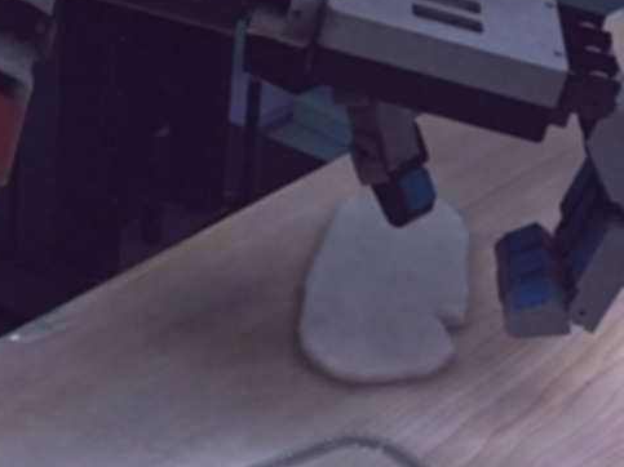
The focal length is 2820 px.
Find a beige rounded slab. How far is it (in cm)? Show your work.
Location: (406, 275)
Edges: (304, 281), (470, 298)
Span in pixels = sqrt((470 - 304)**2 + (298 - 281)**2) = 167 px
Physical span ~ 8.8 cm
Distance = focal length * physical span / span in pixels = 2820 * 8.8 / 167 = 148.6 cm
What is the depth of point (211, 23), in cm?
129.8
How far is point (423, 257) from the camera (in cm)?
151.3
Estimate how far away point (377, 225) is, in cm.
153.7
